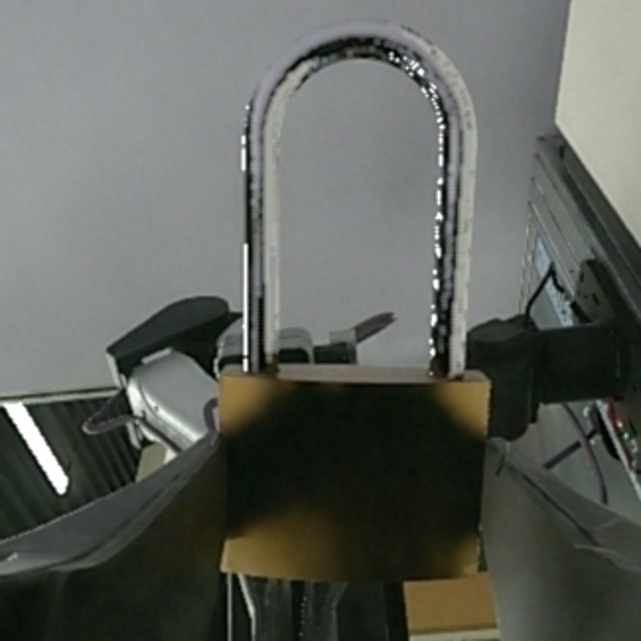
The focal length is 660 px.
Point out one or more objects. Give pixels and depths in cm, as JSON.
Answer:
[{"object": "large brass padlock", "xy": [328, 478], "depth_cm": 13.7}]

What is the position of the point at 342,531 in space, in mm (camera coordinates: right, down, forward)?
(5, 45, 138)

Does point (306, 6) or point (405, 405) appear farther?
point (306, 6)

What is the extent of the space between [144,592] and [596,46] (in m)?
0.585

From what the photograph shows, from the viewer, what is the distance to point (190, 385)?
51.7 cm

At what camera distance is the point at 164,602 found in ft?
0.327

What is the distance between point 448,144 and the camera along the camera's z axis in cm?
13.3

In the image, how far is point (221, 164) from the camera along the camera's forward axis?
29.92 inches

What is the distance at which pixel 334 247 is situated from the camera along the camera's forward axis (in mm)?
831

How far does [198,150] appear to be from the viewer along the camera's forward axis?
749 millimetres

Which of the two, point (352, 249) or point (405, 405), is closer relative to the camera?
point (405, 405)

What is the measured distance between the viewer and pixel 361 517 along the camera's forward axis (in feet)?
0.451

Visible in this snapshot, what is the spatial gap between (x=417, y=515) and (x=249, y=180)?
0.256 ft

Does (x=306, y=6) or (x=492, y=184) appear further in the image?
(x=492, y=184)

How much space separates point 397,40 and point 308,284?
29.00 inches

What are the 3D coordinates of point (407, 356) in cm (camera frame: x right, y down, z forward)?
(6.8, 2.9, 51.3)

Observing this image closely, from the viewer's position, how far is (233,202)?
0.790 metres

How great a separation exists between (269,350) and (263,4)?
604mm
